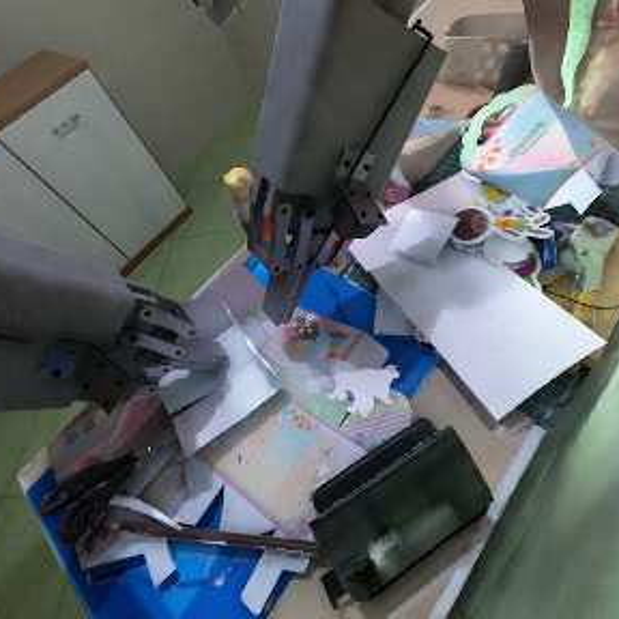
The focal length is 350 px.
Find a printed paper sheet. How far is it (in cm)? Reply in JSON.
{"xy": [319, 338], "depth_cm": 33.2}
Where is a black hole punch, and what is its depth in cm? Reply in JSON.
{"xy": [372, 512], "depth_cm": 19.7}
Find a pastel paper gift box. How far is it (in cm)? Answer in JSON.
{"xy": [553, 153], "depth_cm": 30.4}
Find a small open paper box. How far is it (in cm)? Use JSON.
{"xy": [228, 407], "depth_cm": 29.9}
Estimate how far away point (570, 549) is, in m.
0.153
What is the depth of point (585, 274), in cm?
28.8
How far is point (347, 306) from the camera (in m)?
0.347
